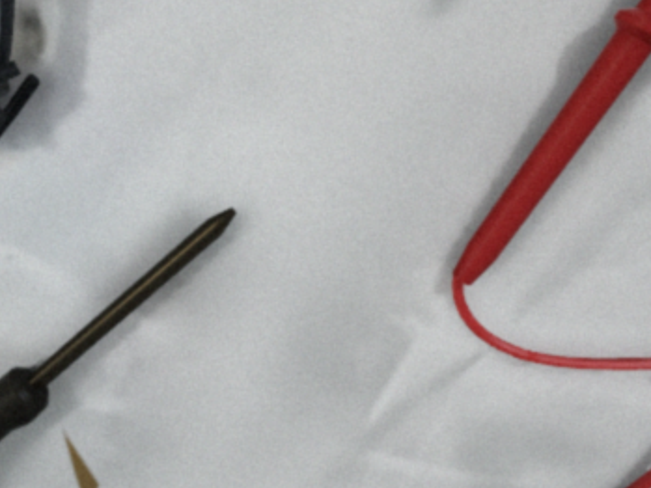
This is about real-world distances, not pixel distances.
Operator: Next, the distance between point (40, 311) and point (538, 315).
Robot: 142mm
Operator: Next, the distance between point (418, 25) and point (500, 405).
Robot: 113mm
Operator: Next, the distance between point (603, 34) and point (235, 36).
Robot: 89mm
